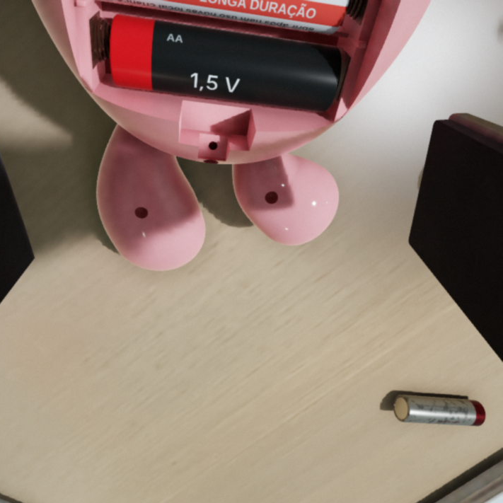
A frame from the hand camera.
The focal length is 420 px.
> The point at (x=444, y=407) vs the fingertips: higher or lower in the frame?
lower
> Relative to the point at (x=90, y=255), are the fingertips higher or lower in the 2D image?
higher
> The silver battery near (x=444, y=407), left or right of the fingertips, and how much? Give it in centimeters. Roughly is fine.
12 cm to the right
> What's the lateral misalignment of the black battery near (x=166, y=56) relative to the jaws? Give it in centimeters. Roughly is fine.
1 cm to the left
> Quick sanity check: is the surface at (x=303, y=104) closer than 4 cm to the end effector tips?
yes
